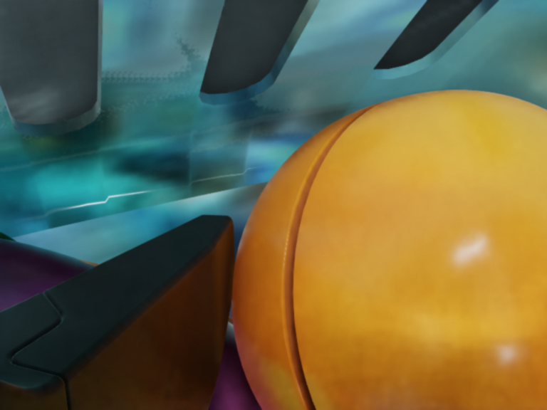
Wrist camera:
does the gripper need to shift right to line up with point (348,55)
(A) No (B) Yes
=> A
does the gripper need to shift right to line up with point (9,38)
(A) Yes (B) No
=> B
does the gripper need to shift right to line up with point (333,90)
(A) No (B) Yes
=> A
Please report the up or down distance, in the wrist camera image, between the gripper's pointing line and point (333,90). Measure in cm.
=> 1.2 centimetres up
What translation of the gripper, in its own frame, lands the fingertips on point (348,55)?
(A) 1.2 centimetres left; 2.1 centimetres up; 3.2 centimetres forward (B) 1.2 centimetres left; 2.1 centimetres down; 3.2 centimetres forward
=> A
